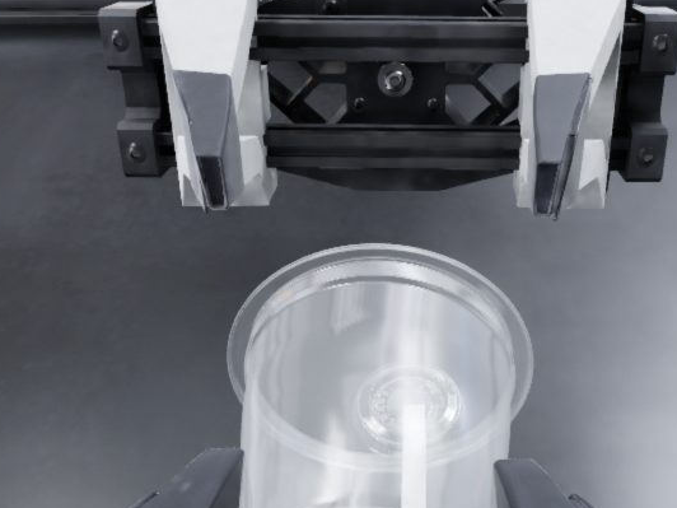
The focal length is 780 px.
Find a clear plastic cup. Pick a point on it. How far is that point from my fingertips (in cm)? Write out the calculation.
Where the fingertips would meet: pixel (372, 507), depth ≈ 9.7 cm
Clear plastic cup: pixel (395, 455), depth ≈ 8.2 cm
Forward = object depth − fingertip depth = 8.2 − 9.7 = -1.5 cm
Right of the fingertips ≈ 0.3 cm
Down from the fingertips ≈ -1.0 cm
Distance = √(forward² + right² + down²) = √((-1.5)² + 0.3² + (-1.0)²) = 1.8 cm
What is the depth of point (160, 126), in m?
0.217
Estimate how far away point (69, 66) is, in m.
0.526
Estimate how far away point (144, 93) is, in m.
0.216
